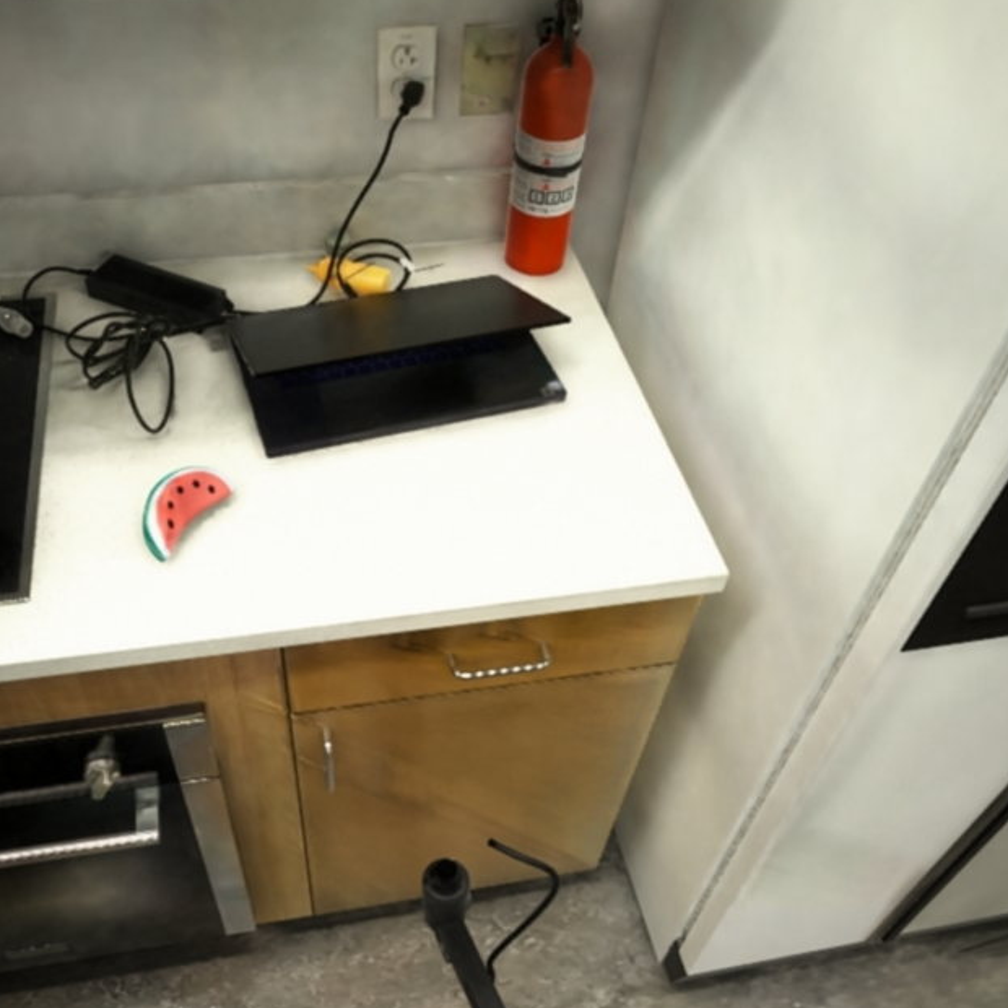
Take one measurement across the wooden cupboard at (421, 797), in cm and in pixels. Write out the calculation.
Actual span ≈ 44.9 cm
Edge pixels: (302, 814), (633, 769)
Span in the image = √((633 - 302)² + (814 - 769)²) = 334 px
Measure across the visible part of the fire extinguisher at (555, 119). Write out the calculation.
Actual span ≈ 8.2 cm
Edge pixels: (518, 114), (586, 124)
Span in the image = √((586 - 518)² + (124 - 114)²) = 69 px
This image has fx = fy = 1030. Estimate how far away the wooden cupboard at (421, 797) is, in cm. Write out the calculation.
Depth = focal length × actual span / span in the image = 1030 × 44.9 / 334 = 138.5 cm
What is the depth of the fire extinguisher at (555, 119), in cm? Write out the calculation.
Depth = focal length × actual span / span in the image = 1030 × 8.2 / 69 = 122.4 cm
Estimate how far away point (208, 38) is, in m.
1.178
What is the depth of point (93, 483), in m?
1.102
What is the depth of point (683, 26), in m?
1.163
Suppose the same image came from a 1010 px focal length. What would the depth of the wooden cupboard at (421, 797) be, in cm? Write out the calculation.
Depth = focal length × actual span / span in the image = 1010 × 44.9 / 334 = 135.8 cm
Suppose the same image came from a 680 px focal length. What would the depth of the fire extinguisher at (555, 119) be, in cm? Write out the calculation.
Depth = focal length × actual span / span in the image = 680 × 8.2 / 69 = 80.8 cm
